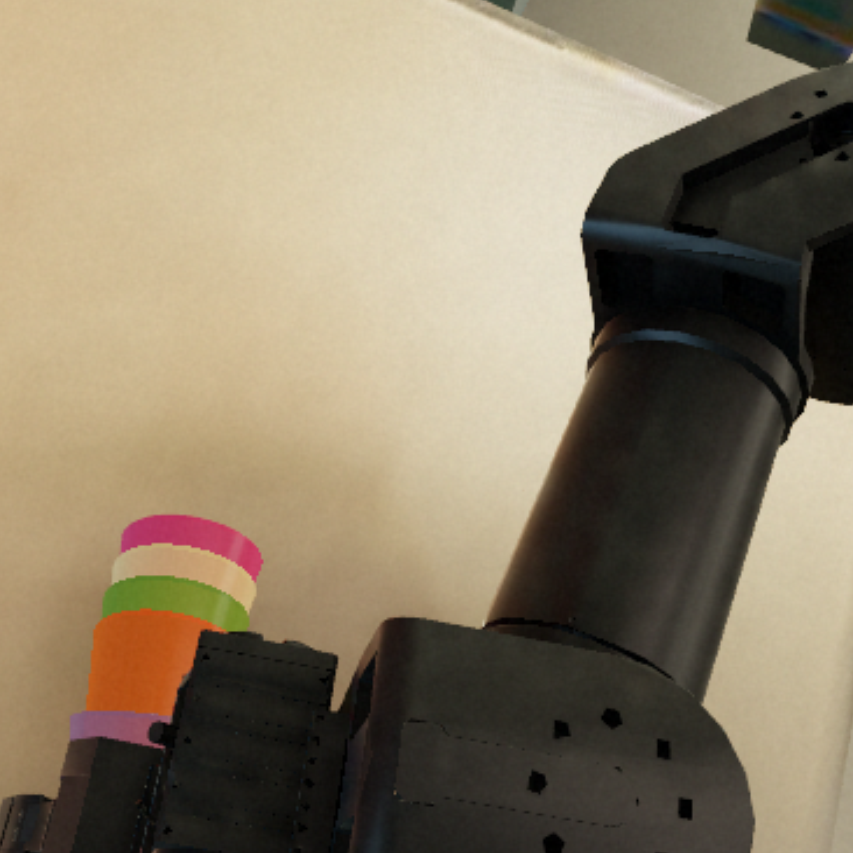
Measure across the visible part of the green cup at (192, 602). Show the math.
True size ≈ 7.1 cm
Edges: (105, 594), (244, 607)
Size in the image = √((244 − 105)² + (607 − 594)²) = 140 px
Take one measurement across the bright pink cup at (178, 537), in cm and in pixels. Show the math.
True size ≈ 7.3 cm
Edges: (127, 526), (260, 557)
Size in the image = √((260 − 127)² + (557 − 526)²) = 137 px
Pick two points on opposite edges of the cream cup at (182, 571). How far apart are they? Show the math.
True size ≈ 7.4 cm
Edges: (117, 557), (255, 588)
Size in the image = √((255 − 117)² + (588 − 557)²) = 141 px
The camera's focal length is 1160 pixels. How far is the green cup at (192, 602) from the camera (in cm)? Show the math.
Depth = focal length × true size / size in the image = 1160 × 7.1 / 140 = 58.8 cm
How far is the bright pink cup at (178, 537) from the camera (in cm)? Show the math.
Depth = focal length × true size / size in the image = 1160 × 7.3 / 137 = 61.8 cm
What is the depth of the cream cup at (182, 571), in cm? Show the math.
Depth = focal length × true size / size in the image = 1160 × 7.4 / 141 = 60.9 cm
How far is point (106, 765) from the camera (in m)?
0.409
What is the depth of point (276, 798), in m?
0.325
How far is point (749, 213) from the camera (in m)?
0.395
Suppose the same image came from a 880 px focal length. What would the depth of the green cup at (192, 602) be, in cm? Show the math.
Depth = focal length × true size / size in the image = 880 × 7.1 / 140 = 44.6 cm
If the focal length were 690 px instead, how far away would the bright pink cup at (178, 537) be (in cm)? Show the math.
Depth = focal length × true size / size in the image = 690 × 7.3 / 137 = 36.8 cm
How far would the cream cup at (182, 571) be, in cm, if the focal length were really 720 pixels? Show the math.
Depth = focal length × true size / size in the image = 720 × 7.4 / 141 = 37.8 cm
